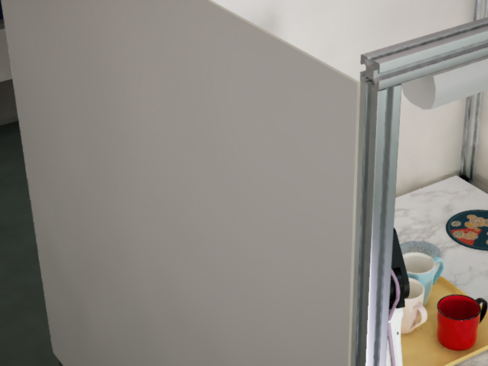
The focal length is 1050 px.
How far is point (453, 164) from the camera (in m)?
2.861
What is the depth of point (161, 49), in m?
1.432
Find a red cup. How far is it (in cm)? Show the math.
Position in the image: (456, 314)
Edges: (459, 350), (462, 294)
Apparent span = √((462 - 459)² + (350 - 294)²) = 56 px
Real span ≈ 11.8 cm
Depth = focal length · real span / apparent span = 1050 · 11.8 / 56 = 221.2 cm
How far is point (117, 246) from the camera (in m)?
1.809
